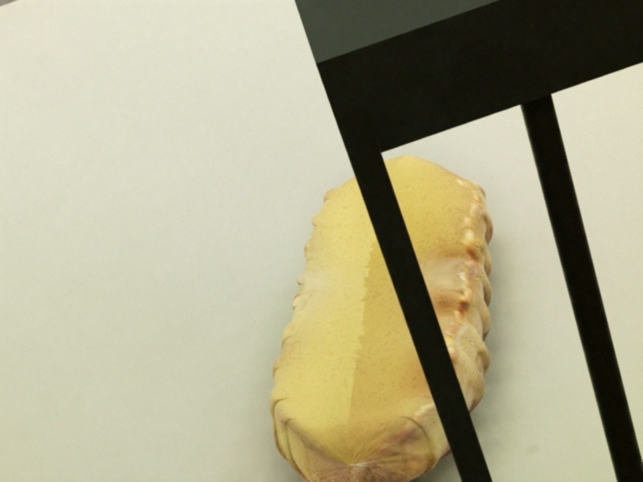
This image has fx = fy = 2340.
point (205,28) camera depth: 1062mm.
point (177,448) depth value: 879mm.
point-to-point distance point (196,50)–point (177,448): 238mm.
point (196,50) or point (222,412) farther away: Point (196,50).
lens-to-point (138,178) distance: 998mm.
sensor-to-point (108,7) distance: 1093mm.
